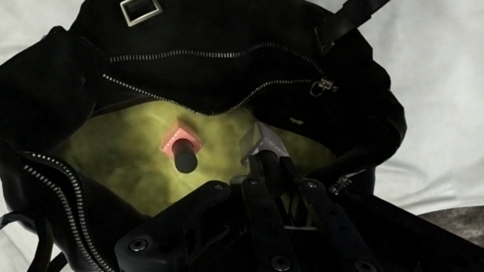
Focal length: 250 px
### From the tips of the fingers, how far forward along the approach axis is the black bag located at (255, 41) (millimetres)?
About 69 millimetres.

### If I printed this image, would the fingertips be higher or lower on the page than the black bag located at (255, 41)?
Lower.

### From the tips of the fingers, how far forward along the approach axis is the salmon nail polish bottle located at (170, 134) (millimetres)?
About 53 millimetres.

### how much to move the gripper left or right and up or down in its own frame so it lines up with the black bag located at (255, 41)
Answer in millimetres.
6 millimetres left / 80 millimetres up.

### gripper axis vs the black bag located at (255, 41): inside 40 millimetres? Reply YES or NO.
NO

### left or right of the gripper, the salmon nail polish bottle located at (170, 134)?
Left.

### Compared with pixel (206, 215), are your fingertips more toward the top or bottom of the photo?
Top.

